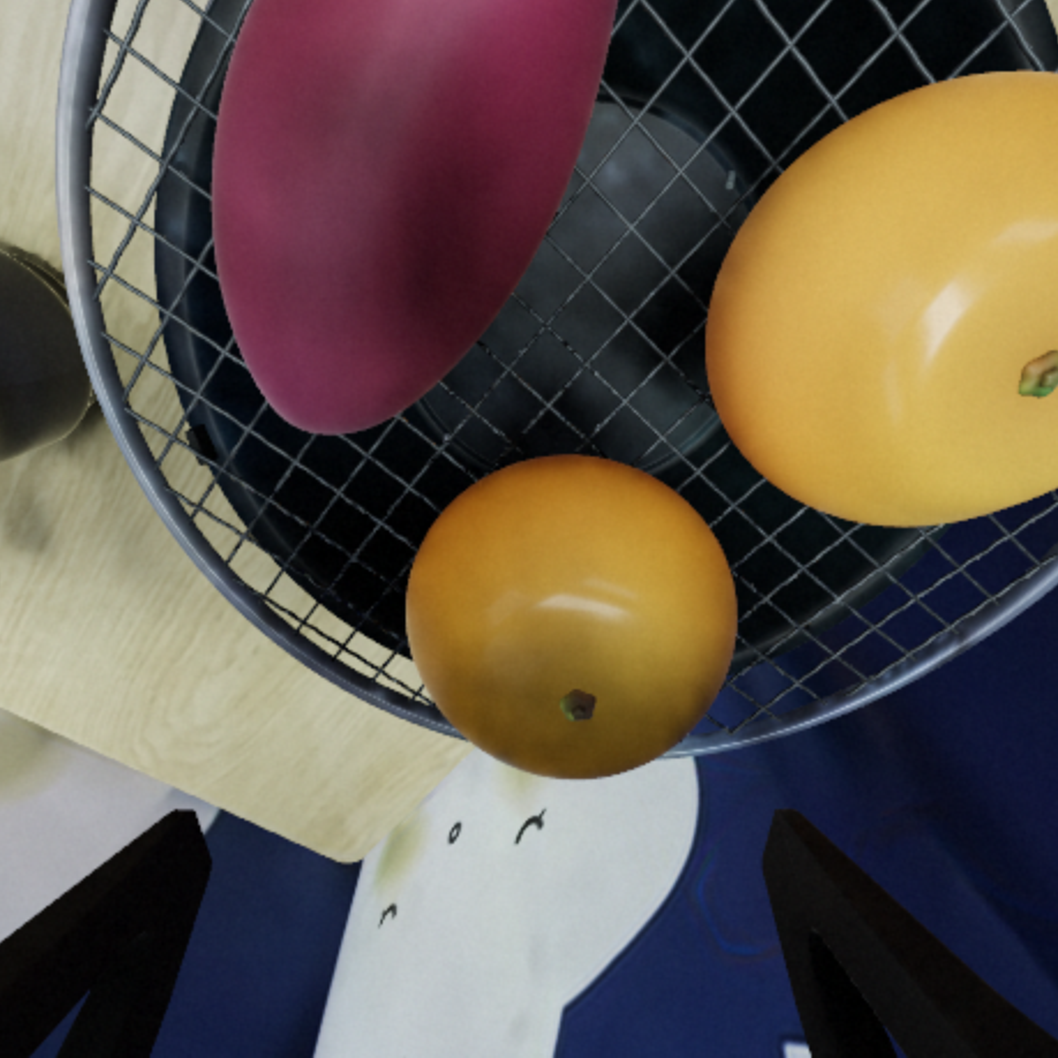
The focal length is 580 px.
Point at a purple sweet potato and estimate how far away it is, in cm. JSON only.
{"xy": [351, 164], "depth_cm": 8.0}
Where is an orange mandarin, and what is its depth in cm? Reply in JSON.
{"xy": [628, 614], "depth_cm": 10.7}
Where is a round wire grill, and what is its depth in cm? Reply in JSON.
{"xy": [81, 109], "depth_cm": 11.9}
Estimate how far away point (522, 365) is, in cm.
24.5
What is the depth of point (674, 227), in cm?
22.0
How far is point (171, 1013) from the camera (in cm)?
39.0
